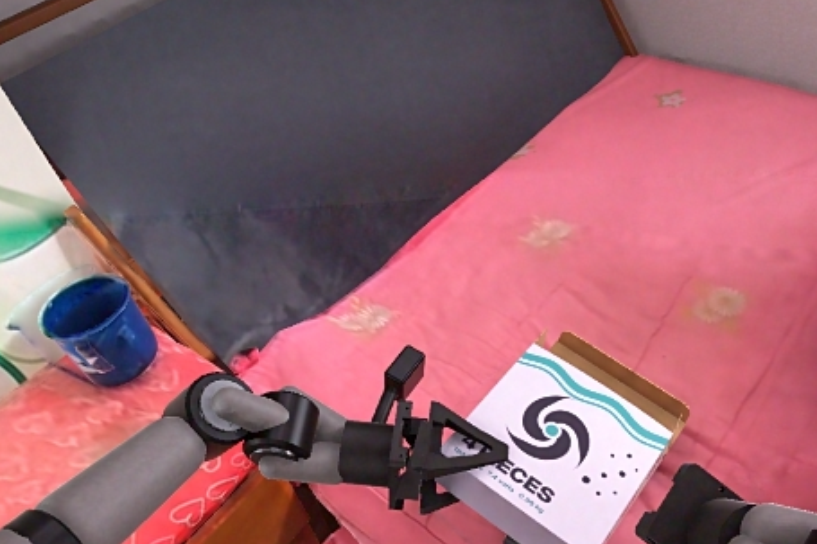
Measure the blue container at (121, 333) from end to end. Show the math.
True size: about 12.4 cm
Opposite edges: (63, 285), (147, 368)
Size in the image = sqrt((147 - 63)^2 + (368 - 285)^2) = 118 px
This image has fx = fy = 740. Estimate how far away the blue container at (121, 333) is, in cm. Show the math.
Distance from the camera = focal length * true size / size in the image = 740 * 12.4 / 118 = 77.8 cm
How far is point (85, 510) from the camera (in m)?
0.507
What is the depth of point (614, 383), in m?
0.767
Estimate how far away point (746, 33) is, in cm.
126.4
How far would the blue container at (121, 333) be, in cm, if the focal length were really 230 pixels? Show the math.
Distance from the camera = focal length * true size / size in the image = 230 * 12.4 / 118 = 24.2 cm
